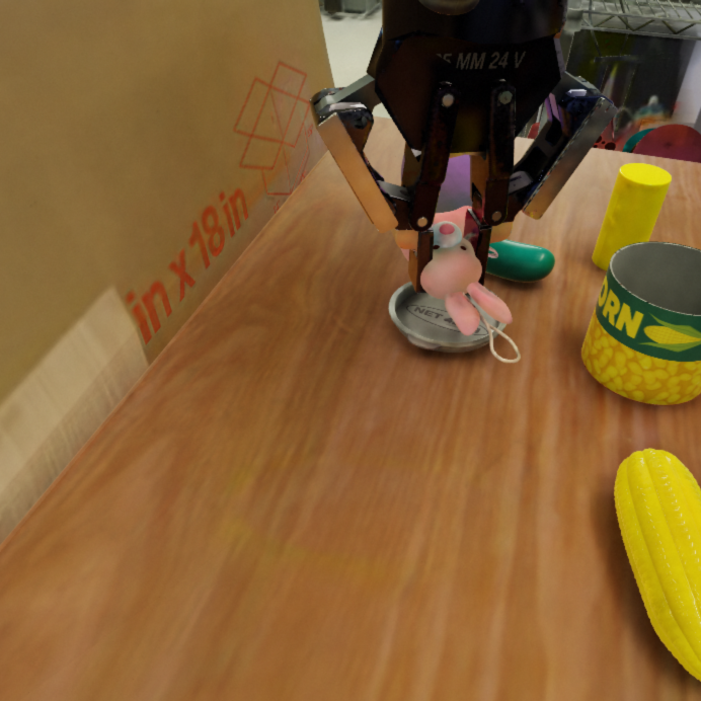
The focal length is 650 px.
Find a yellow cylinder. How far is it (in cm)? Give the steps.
Pixel: (628, 203)
Endpoints: (606, 210), (654, 226)
Size in pixels = √((654 − 606)² + (226 − 210)²) = 51 px
True size ≈ 2.9 cm
Distance from the camera = focal length × true size / size in pixels = 650 × 2.9 / 51 = 37.0 cm
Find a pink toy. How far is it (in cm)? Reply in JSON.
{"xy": [457, 278], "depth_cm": 32.6}
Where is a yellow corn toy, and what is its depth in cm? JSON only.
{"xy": [658, 511], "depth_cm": 23.7}
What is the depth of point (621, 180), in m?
0.380
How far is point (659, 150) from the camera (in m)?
1.521
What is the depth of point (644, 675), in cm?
22.2
